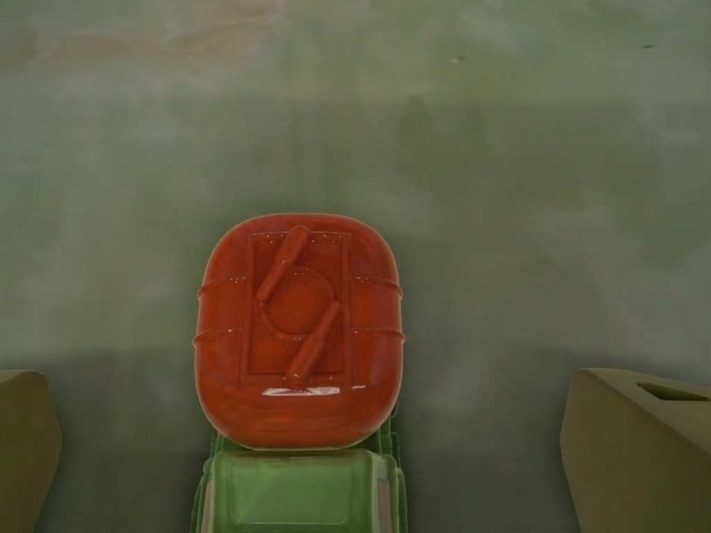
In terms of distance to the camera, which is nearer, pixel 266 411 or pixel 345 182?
pixel 266 411

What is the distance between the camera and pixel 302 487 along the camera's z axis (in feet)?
0.23

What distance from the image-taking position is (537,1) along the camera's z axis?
145 millimetres

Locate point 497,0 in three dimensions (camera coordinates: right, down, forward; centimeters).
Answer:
(3.3, -6.2, 14.5)

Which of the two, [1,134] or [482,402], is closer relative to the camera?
[482,402]

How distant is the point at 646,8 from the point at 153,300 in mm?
127

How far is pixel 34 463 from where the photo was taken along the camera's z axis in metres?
0.08

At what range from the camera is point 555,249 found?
0.12m

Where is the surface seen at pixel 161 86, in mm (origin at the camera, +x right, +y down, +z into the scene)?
(-41, -38, 133)

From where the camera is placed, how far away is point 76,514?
3.79 inches

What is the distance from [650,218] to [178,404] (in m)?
0.09

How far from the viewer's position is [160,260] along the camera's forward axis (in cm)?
11.5

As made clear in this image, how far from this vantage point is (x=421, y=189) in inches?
4.83

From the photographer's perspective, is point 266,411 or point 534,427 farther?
point 534,427

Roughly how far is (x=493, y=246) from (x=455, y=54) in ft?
0.16

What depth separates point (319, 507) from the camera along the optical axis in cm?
6.9

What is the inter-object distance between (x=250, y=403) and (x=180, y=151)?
2.85 inches
